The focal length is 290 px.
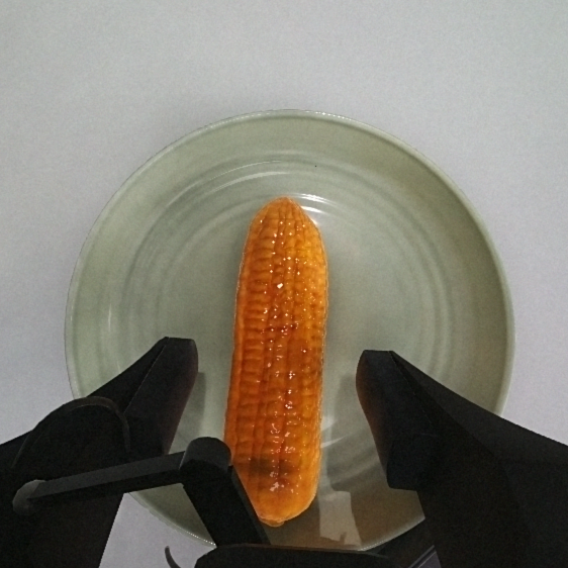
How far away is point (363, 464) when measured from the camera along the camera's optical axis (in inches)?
5.36

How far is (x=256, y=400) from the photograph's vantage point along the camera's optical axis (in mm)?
104

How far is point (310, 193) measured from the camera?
0.155 m

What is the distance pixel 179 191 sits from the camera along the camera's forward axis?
14.8 centimetres

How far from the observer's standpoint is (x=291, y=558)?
0.026m

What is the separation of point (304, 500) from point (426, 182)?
143 millimetres

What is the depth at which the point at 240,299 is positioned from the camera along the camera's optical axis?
0.114 meters

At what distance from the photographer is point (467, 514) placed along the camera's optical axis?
64 millimetres

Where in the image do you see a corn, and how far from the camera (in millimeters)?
(295, 327), 110 millimeters

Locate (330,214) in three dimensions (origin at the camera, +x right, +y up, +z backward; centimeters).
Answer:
(2.4, 3.7, -15.4)

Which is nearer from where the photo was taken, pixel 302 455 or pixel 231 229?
pixel 302 455

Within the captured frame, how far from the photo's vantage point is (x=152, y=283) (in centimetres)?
14.8

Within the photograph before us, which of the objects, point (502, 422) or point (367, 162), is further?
point (367, 162)

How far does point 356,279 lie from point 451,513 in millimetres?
98

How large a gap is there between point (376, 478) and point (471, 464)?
8.4 cm

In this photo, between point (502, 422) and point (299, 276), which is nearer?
point (502, 422)

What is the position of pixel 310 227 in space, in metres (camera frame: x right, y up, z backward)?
(0.011, 0.024, -0.124)

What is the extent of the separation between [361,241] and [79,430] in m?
0.137
